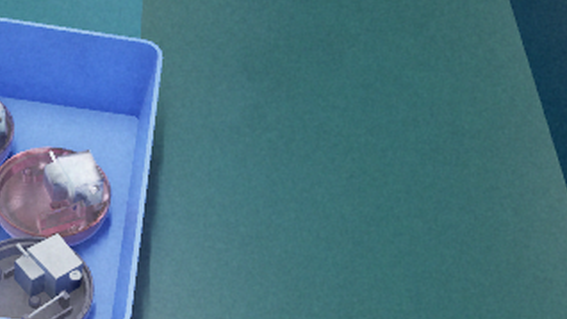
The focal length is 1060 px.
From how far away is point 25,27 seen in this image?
596 millimetres

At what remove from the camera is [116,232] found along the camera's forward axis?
22.74 inches

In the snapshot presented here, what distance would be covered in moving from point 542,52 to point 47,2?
14.01 inches

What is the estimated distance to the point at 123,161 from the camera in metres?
0.614

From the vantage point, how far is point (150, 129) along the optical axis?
560 mm

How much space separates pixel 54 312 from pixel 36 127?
0.136 m

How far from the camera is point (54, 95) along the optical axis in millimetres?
628

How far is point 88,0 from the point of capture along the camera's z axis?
71.6 centimetres

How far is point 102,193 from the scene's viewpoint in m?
0.580

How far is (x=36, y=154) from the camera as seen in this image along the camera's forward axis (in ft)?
1.916

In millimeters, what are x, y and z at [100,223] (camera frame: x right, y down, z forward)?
(-98, 34, 563)

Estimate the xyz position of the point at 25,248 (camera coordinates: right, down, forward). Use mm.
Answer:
(-134, 46, 543)

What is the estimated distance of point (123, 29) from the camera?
704 mm

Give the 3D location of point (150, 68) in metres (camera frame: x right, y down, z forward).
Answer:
(-0.077, -0.053, 0.612)
